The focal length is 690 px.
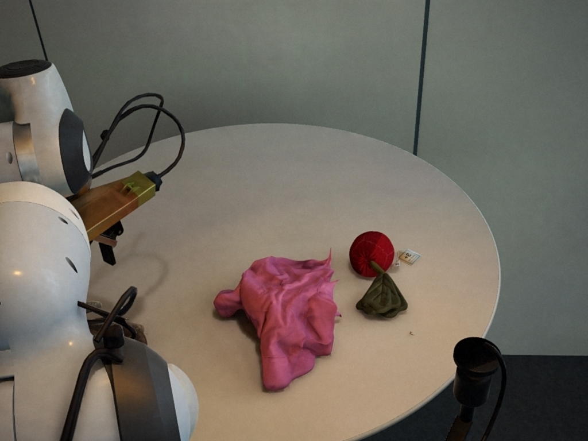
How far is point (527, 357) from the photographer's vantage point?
2.470m

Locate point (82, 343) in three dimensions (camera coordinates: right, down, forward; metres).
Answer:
(-0.149, 0.087, 0.490)

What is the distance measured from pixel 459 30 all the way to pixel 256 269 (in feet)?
3.108

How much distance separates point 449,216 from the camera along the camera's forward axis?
135.6cm

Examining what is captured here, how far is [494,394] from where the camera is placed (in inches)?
92.46

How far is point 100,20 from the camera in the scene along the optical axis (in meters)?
1.768

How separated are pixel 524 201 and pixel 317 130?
30.55 inches

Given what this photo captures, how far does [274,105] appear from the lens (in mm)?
1897

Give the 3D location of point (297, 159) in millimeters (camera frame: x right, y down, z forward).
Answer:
(8, -134, 1537)

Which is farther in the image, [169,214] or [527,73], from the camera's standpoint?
[527,73]

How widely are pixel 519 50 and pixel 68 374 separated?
1.582 meters

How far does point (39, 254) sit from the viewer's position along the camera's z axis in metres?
0.492

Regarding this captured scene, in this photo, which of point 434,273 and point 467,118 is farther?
point 467,118

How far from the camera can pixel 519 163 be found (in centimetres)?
197.7

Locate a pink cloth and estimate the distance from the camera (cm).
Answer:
(293, 303), 106.3 cm

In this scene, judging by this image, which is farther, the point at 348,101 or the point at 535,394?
the point at 535,394

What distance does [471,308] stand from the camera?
3.798ft

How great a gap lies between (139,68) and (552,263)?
1394mm
